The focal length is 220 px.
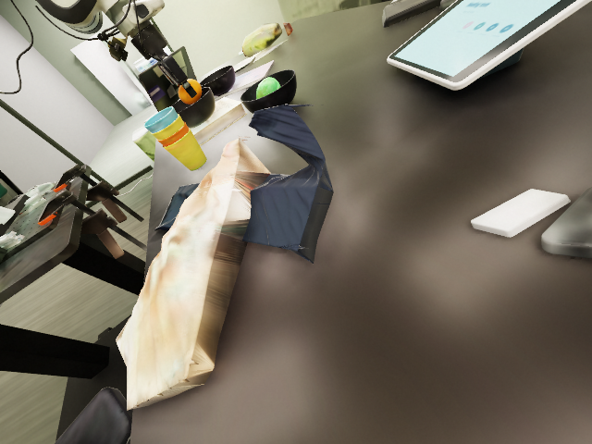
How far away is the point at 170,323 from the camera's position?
0.243 meters

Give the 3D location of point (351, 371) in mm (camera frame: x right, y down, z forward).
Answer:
(49, 130, 191)

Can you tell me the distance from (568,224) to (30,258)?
34.02 inches

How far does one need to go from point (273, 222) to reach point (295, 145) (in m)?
0.114

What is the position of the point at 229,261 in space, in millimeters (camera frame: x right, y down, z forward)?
(-88, 52, 293)

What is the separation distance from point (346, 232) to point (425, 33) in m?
0.504

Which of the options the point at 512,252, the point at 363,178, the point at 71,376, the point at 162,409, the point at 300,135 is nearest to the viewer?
the point at 512,252

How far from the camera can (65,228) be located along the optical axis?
515 mm

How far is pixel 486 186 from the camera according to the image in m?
0.254

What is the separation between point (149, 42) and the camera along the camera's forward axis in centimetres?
55.4

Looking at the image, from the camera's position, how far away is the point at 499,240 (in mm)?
214

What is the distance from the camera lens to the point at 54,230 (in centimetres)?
53.1

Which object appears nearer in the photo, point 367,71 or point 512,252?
point 512,252

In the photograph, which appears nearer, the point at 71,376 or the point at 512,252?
the point at 512,252

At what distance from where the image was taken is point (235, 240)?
30.7 cm

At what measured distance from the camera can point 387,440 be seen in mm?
158

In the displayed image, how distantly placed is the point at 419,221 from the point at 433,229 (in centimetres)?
1.8
